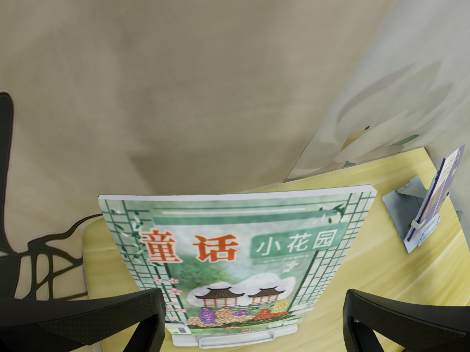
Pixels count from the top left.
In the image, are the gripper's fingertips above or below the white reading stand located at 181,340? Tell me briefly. The gripper's fingertips appear above the white reading stand located at 181,340 in the image.
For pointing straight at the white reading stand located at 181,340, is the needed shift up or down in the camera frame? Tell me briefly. Move down in the image.
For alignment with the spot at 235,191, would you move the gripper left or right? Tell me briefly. The spot at 235,191? left.
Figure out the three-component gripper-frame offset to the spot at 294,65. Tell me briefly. Estimate: 0.029 m to the right, 0.127 m up and 0.074 m forward.
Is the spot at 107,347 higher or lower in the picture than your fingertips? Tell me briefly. The spot at 107,347 is lower in the picture.
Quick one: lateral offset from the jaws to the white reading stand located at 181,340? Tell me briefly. Roughly 0.117 m to the left.
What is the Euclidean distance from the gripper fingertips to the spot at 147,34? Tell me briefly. I'd put it at 0.137 m.
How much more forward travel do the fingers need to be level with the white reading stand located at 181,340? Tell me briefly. Around 0.167 m forward.
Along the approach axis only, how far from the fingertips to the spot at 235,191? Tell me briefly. It's 0.280 m.
